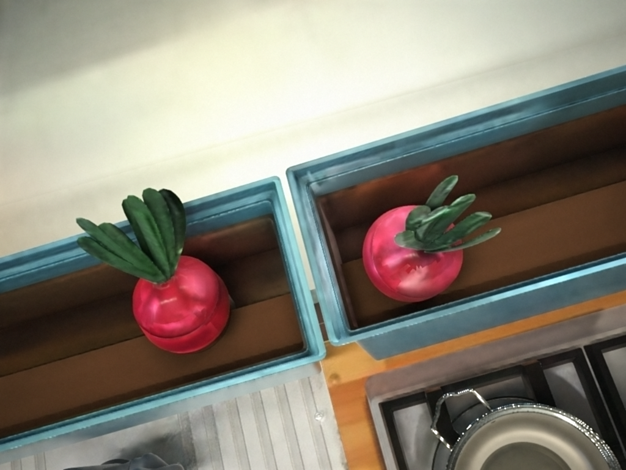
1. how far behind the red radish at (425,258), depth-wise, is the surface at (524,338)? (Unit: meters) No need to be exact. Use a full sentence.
The surface at (524,338) is more remote from the camera than the red radish at (425,258) by 0.14 m.
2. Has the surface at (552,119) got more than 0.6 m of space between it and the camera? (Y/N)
N
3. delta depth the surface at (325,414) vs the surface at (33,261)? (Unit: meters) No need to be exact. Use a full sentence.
The depth offset of the surface at (325,414) relative to the surface at (33,261) is 0.11 m.
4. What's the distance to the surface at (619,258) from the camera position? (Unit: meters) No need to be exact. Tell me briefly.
The surface at (619,258) sits 0.33 m from the camera.
